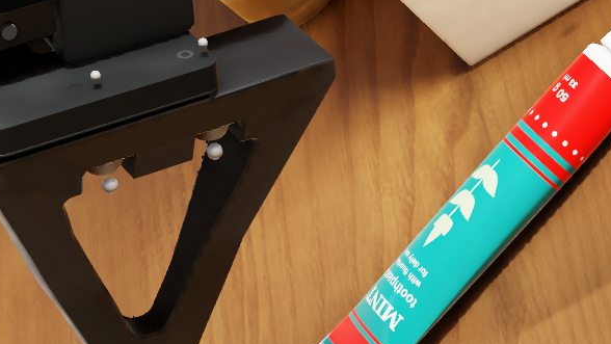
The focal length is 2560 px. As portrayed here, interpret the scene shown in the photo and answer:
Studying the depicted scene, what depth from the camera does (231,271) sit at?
0.816 meters

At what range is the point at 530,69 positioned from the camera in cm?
77.5

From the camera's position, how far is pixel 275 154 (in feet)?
1.548

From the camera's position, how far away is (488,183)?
72.9cm

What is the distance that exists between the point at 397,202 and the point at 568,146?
7.6 centimetres

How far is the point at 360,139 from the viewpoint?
809 millimetres

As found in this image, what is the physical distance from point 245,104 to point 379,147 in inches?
13.64

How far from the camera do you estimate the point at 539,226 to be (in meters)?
0.736

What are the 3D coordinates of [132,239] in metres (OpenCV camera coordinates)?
(-0.058, 0.023, 0.858)

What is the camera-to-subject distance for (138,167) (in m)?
0.454

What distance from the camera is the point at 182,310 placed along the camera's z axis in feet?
1.612

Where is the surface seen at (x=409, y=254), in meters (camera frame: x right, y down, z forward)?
(0.030, 0.024, 0.737)

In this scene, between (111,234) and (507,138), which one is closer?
(507,138)

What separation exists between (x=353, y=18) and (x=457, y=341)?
0.152 metres

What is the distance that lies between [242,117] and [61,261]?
0.042 meters

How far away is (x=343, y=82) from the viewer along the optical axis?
0.830 meters

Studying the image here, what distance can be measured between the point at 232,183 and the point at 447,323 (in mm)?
273

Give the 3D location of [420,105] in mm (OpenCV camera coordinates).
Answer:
(36, -21, 799)

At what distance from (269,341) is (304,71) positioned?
0.335 metres
